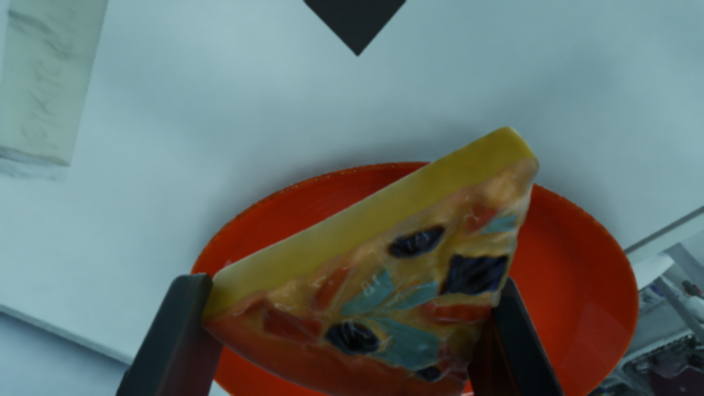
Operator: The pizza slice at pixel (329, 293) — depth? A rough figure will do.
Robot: It's roughly 7 cm from the lens.
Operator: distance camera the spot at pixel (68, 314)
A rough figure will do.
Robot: Maybe 19 cm.
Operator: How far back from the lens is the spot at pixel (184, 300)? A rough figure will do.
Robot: About 7 cm.
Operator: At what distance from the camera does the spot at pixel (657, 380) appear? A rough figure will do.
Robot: 118 cm, roughly.
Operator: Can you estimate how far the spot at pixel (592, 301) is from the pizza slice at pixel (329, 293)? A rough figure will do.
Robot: 15 cm or so.
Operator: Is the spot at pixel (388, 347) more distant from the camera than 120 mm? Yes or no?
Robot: No.
